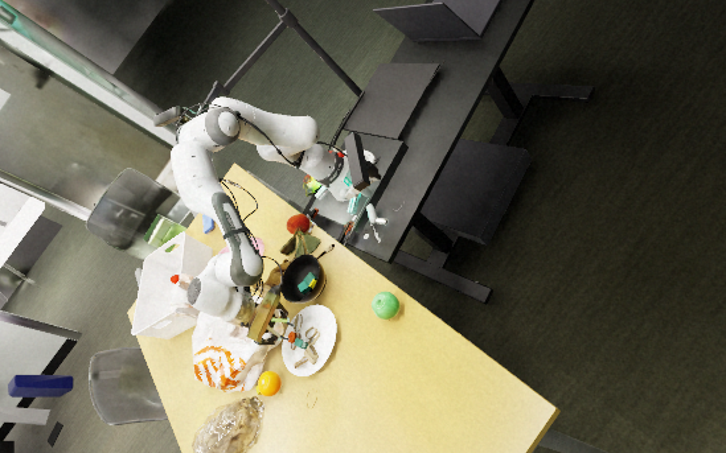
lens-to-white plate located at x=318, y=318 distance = 1.51 m
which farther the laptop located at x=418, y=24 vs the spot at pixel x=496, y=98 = The spot at pixel x=496, y=98
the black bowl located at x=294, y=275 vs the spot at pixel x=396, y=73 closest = The black bowl located at x=294, y=275
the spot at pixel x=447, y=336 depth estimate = 1.22 m
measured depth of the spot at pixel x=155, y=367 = 1.94 m
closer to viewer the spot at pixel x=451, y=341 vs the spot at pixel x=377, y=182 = The spot at pixel x=451, y=341
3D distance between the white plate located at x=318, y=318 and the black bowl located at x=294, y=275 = 0.20 m
